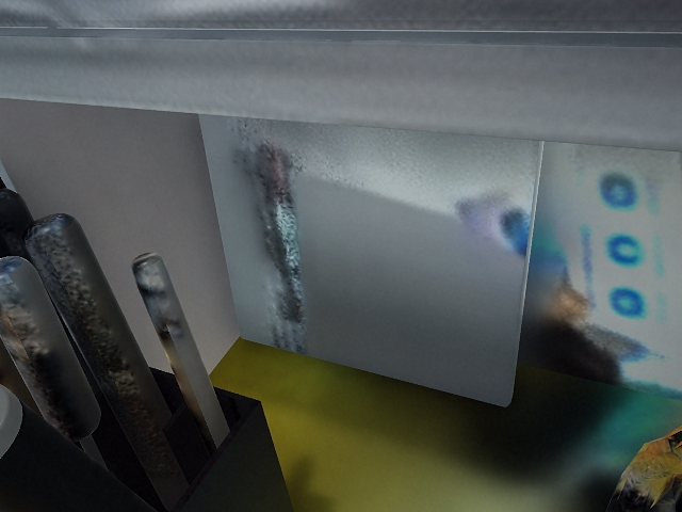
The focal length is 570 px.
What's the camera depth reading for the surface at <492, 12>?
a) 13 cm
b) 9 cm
b

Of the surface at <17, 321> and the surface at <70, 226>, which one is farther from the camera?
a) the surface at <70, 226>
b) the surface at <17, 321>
a

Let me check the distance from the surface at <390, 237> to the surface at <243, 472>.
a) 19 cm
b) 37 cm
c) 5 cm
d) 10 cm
d

